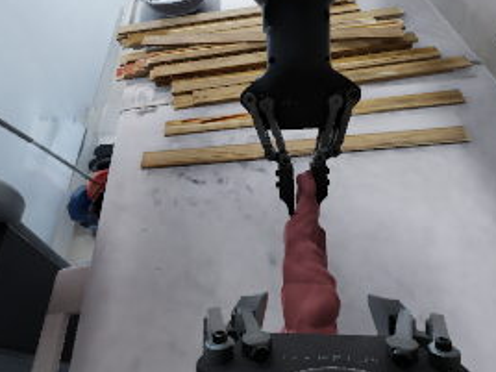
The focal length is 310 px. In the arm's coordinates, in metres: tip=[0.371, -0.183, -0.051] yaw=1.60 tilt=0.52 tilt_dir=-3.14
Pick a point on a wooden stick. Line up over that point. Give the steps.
Wooden stick: pixel (402, 106)
Spot straight below the gripper: (315, 297)
Error right in the image ≈ 0.160 m
Error up in the image ≈ 0.340 m
Image right, in the arm's axes = (cos(yaw), sin(yaw)) = (cos(1.60), sin(1.60)) = (-0.029, 1.000)
Image up, in the arm's axes = (-sin(yaw), cos(yaw)) = (-1.000, -0.029)
Move = error right · image right + error up · image up = 0.160 · (-0.029, 1.000) + 0.340 · (-1.000, -0.029) = (-0.345, 0.150) m
Target = tip + move = (0.371, -0.183) + (-0.345, 0.150) = (0.026, -0.033) m
Length of the move = √((-0.345)² + 0.150²) = 0.376 m
Lined up already (within 0.02 m)? 0.376 ≥ 0.02, so no
